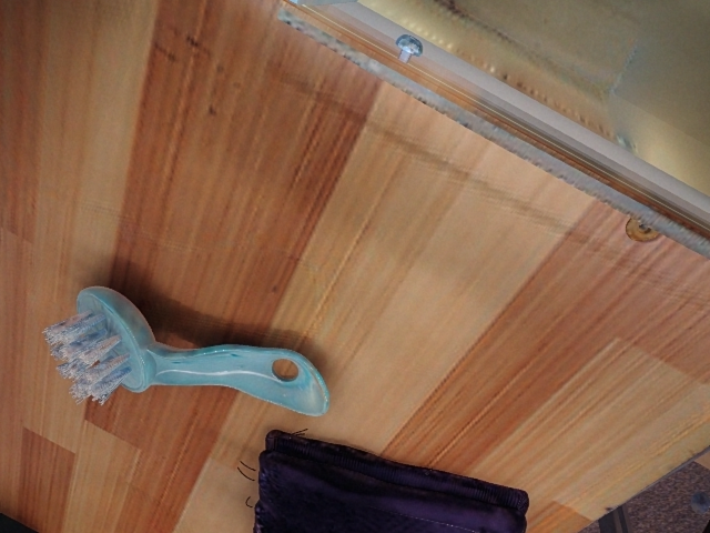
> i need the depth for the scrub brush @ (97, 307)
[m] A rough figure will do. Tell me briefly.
Approximately 0.16 m.
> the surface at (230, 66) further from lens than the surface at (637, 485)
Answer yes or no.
No.
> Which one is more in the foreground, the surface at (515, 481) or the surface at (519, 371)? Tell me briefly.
Going with the surface at (519, 371).
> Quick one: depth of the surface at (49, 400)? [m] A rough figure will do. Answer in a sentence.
The camera is 0.22 m from the surface at (49, 400).
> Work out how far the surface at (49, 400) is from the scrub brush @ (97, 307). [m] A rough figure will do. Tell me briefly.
0.09 m
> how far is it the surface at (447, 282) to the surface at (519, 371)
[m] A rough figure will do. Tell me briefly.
About 0.04 m apart.
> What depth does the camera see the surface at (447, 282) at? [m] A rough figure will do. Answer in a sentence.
It's about 0.14 m away.
